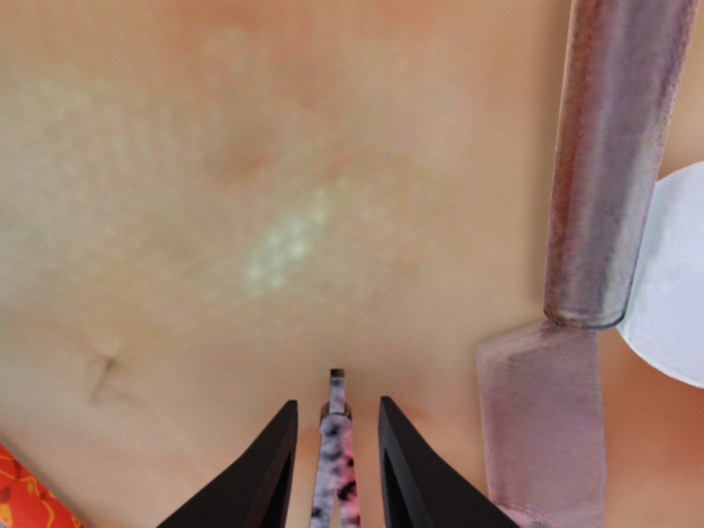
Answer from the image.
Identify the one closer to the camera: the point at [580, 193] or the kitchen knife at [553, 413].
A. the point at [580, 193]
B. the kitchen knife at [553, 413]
A
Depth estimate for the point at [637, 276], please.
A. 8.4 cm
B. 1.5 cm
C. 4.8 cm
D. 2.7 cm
A
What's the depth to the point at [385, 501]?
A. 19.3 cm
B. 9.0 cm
B
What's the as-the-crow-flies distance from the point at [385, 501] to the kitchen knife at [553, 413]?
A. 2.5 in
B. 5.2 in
A
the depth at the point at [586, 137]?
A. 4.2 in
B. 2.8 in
B
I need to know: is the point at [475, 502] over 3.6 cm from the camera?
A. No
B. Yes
B
